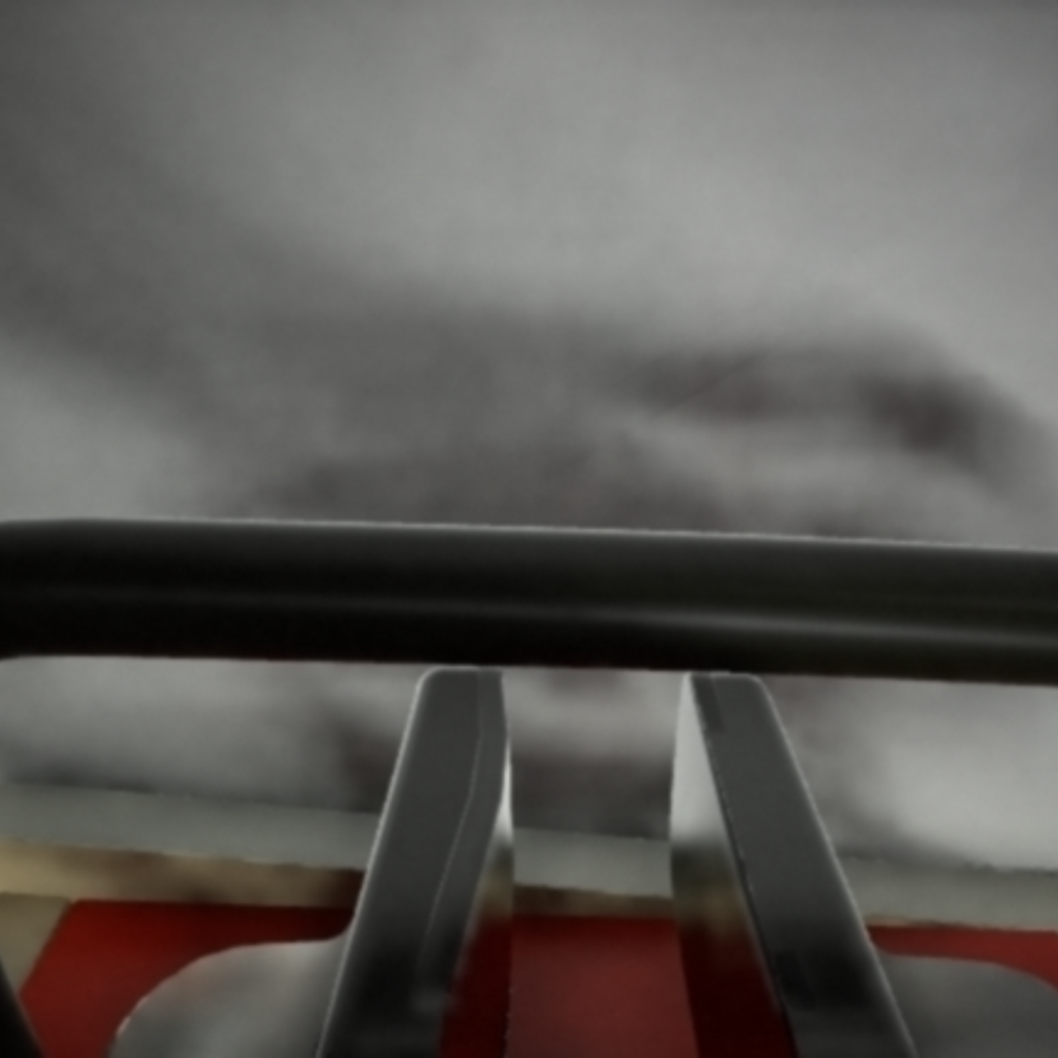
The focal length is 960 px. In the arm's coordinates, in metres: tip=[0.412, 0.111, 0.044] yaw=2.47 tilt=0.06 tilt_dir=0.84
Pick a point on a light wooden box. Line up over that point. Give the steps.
Light wooden box: pixel (45, 892)
Spot straight below the gripper: (590, 613)
Gap right in the image ≈ -0.062 m
Gap up in the image ≈ -0.031 m
Image right, in the arm's axes = (cos(yaw), sin(yaw)) = (cos(2.47), sin(2.47)) = (-0.783, 0.622)
Image up, in the arm's axes = (-sin(yaw), cos(yaw)) = (-0.622, -0.783)
Move = gap right × image right + gap up × image up = -0.062 × (-0.783, 0.622) + (-0.031) × (-0.622, -0.783) = (0.068, -0.014) m
Target = tip + move = (0.412, 0.111) + (0.068, -0.014) = (0.480, 0.097) m
Length of the move = √(0.068² + (-0.014)²) = 0.069 m
Lined up to begin with (within 0.02 m)? 0.069 ≥ 0.02, so no
